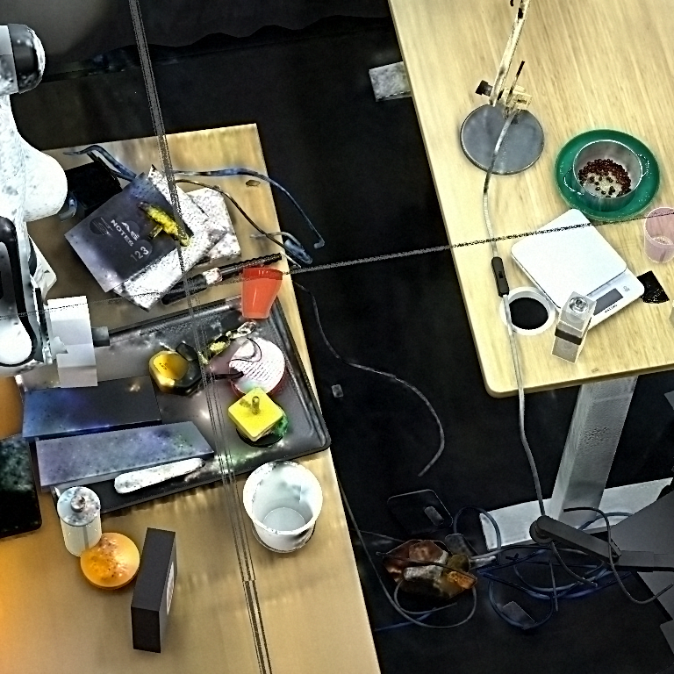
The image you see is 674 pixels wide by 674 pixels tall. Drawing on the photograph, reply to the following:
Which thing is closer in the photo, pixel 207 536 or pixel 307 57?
pixel 207 536

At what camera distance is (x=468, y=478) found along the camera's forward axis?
4.92 meters

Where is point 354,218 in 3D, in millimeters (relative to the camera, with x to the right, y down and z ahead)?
(38, -248, 5197)

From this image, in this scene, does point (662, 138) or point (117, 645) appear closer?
point (117, 645)

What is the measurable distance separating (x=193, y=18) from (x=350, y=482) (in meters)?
1.09

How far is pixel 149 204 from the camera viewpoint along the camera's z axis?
168.48 inches

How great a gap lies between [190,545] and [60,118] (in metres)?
1.51

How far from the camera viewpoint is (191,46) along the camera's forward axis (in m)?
5.36

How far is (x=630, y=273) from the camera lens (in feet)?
13.85

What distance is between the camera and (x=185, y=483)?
13.498 feet

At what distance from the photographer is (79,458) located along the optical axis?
4.10 metres

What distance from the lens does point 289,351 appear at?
423.2 centimetres

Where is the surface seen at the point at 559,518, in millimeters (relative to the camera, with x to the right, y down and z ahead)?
(430, 350, 4790)

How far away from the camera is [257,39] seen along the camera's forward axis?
5.37m

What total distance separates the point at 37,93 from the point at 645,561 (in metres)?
2.13

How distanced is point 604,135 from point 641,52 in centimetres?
20.3

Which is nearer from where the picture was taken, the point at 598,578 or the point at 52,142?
the point at 598,578
